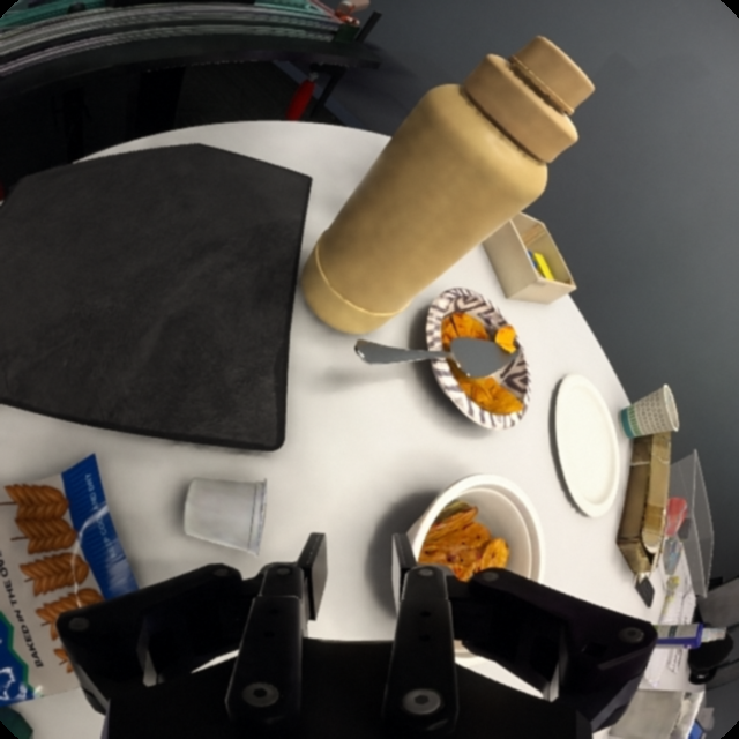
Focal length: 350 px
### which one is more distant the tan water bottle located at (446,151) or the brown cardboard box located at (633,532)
the brown cardboard box

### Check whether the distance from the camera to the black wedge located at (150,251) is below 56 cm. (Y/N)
Y

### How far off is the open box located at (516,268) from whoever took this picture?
roughly 44.1 cm

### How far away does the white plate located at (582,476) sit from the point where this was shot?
roughly 42.5 cm

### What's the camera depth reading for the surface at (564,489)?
roughly 39.5 cm

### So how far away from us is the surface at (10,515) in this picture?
roughly 11.4 cm

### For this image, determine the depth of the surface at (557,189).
roughly 129.7 cm

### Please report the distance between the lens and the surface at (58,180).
roughly 20.1 cm

